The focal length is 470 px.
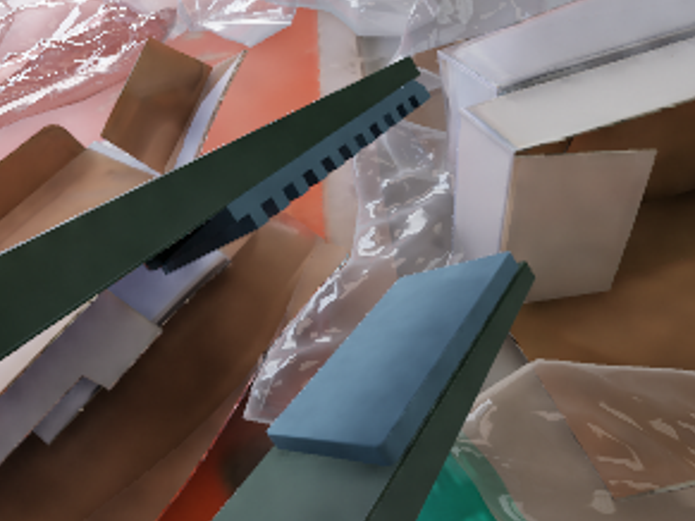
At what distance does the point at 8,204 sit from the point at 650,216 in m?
0.388

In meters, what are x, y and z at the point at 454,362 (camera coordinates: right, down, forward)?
(0.012, 0.014, 0.070)

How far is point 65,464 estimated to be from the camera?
191 millimetres

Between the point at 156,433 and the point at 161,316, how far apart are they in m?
0.060

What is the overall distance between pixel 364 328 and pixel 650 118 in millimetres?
221

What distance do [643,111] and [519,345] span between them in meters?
0.104

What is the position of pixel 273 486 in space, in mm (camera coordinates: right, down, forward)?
(-12, 31, 63)

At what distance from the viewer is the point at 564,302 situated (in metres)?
0.261

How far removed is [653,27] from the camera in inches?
9.55

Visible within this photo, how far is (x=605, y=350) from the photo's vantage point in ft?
0.808

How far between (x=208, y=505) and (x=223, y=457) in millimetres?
22

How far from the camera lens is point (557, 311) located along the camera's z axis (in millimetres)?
258

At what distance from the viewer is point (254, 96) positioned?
16.12 inches

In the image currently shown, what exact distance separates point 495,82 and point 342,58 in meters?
0.240

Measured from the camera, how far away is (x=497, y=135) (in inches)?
8.14

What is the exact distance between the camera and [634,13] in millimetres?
250

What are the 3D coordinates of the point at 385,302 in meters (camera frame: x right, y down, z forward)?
(0.004, 0.008, 0.095)

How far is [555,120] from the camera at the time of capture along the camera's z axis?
0.688 feet
